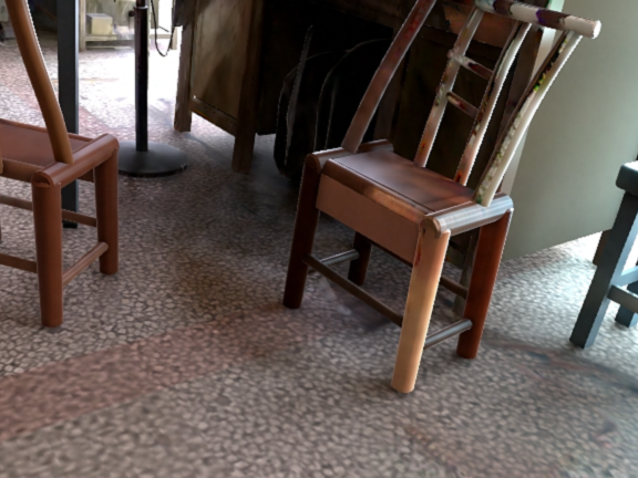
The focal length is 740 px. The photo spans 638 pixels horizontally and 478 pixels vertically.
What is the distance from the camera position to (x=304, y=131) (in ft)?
7.740

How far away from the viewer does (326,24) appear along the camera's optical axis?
2.449m

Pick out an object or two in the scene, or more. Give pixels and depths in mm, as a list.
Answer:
- wooden chair (382, 218): 1477 mm

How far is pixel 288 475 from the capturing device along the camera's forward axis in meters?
1.265

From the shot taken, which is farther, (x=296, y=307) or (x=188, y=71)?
(x=188, y=71)

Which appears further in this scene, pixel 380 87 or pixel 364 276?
pixel 364 276

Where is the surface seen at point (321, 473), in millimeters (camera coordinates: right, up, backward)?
(5, -403, -1281)

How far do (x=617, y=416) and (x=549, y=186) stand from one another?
56.8 cm

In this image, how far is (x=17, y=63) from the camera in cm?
333.5

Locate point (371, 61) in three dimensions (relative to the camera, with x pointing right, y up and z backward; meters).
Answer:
(0.146, 0.494, -2.078)

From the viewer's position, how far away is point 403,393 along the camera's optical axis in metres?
1.519

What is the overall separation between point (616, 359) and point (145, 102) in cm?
155.4

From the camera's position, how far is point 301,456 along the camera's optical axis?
131.1cm

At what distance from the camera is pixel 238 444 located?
131.5 cm

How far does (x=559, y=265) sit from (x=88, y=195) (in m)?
1.388

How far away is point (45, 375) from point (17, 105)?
1725mm

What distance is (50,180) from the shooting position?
1.408 meters

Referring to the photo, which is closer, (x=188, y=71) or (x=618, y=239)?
(x=618, y=239)
